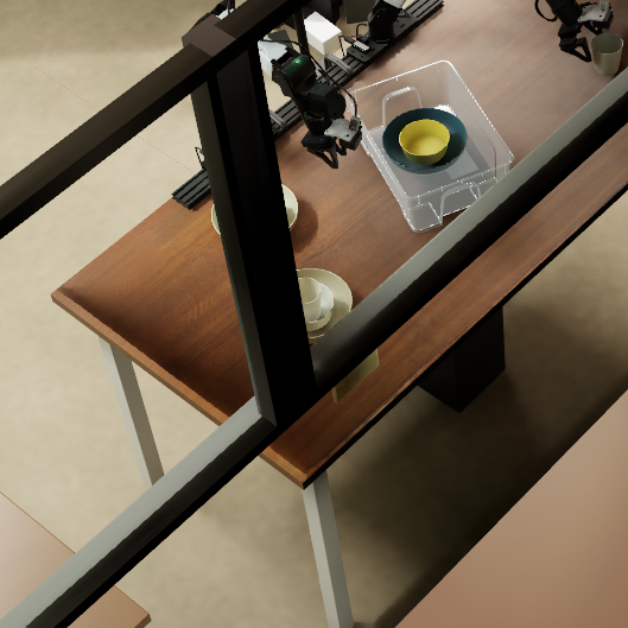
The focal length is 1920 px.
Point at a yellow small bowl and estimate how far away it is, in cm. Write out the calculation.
Location: (429, 140)
Opposite edges: (400, 142), (448, 142)
Apparent span = 448 - 400 = 48 px
Physical span ≈ 11.4 cm
Distance from the camera = focal length · physical span / apparent span = 1920 · 11.4 / 48 = 456.0 cm
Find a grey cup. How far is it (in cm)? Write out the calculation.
Location: (603, 59)
Opposite edges: (607, 33), (607, 75)
Apparent span = 75 - 33 = 42 px
Physical span ≈ 10.3 cm
Distance from the camera = focal length · physical span / apparent span = 1920 · 10.3 / 42 = 470.9 cm
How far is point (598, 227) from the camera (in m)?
5.351
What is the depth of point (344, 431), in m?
4.058
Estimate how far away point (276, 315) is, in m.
3.395
